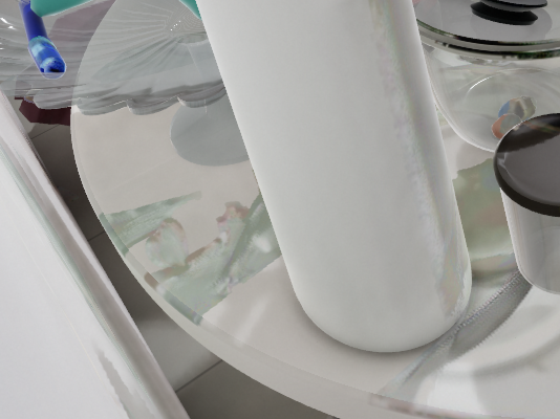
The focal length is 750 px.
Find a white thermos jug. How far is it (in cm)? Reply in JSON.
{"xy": [313, 63], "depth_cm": 31.7}
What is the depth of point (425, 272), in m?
0.402
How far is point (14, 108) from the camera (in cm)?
202.1
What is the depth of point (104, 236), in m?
1.587
